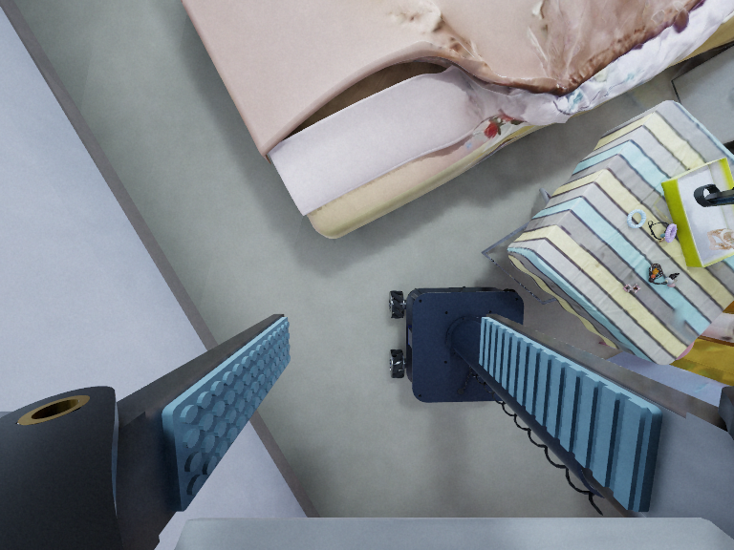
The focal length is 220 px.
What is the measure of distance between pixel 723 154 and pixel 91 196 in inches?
90.94

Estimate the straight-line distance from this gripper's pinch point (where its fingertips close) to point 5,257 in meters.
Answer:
1.22

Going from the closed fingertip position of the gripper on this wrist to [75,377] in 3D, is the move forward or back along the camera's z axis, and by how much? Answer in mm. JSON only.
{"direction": "forward", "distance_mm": 561}

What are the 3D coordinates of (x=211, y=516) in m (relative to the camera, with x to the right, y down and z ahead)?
(-0.584, 0.907, 0.831)

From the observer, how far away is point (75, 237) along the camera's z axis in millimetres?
847

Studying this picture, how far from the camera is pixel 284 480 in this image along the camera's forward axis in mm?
1217

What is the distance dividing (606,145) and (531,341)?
1.12 meters

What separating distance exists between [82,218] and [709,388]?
2.69 meters

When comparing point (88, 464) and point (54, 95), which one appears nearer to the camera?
point (88, 464)

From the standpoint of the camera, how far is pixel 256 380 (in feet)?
0.23

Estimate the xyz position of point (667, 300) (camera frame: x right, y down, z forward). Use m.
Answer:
(0.958, 0.081, 0.704)

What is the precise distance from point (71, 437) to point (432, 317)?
3.224ft

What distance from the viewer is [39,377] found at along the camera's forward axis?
0.61 m

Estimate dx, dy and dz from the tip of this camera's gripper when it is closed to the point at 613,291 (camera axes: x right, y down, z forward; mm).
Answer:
(770, 25, 584)

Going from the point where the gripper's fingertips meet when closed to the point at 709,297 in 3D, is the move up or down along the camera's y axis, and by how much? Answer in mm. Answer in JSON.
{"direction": "down", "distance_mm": 43}

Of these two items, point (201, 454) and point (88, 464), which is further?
point (201, 454)

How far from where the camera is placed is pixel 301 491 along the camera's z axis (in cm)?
127.9

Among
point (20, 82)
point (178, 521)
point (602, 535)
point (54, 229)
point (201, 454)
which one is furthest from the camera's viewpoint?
point (20, 82)

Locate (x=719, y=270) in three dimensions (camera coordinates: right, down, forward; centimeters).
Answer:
(111.2, -1.4, 69.8)

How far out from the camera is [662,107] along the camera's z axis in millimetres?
654

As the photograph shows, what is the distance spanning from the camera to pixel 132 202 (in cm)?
114.1

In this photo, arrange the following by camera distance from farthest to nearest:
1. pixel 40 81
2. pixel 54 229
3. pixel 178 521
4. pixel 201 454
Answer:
pixel 40 81 → pixel 54 229 → pixel 178 521 → pixel 201 454

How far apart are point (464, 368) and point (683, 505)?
1.06 meters

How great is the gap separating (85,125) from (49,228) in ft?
2.34

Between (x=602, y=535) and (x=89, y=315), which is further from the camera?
(x=89, y=315)

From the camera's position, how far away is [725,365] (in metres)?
0.99

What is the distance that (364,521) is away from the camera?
0.02 metres
